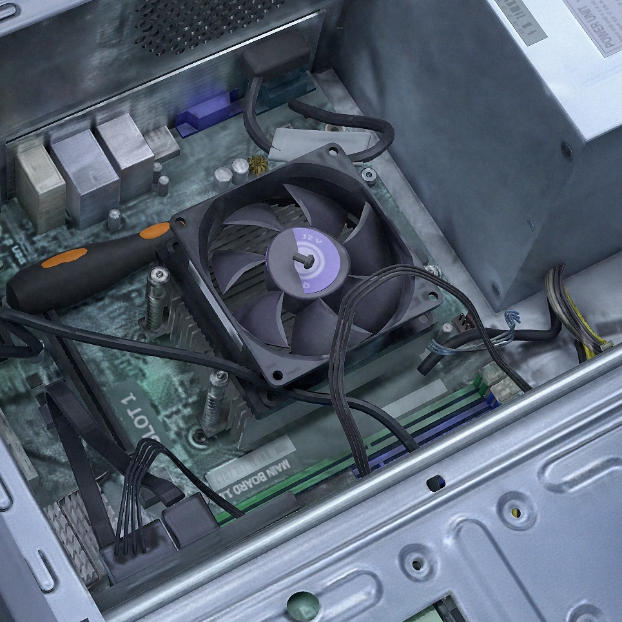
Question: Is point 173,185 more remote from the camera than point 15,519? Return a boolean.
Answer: true

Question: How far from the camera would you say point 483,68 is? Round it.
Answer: 28 inches

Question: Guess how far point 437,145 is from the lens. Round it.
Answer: 30 inches

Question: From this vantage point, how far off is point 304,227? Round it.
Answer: 28 inches

